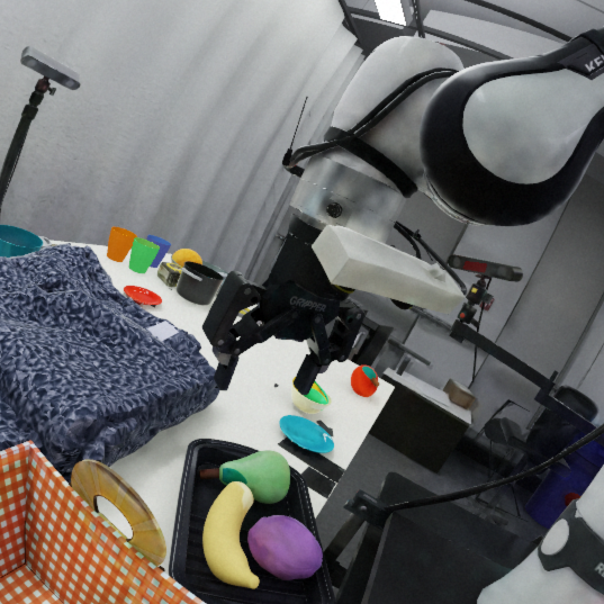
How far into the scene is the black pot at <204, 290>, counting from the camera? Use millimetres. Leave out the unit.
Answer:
1002
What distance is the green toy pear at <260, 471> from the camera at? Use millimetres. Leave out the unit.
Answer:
407
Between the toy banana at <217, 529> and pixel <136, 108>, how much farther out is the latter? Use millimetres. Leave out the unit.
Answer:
1076
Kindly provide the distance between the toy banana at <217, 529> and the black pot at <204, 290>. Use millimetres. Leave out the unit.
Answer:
742
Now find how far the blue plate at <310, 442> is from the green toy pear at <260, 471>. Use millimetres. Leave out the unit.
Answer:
218
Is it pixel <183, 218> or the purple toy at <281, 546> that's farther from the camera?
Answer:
pixel <183, 218>
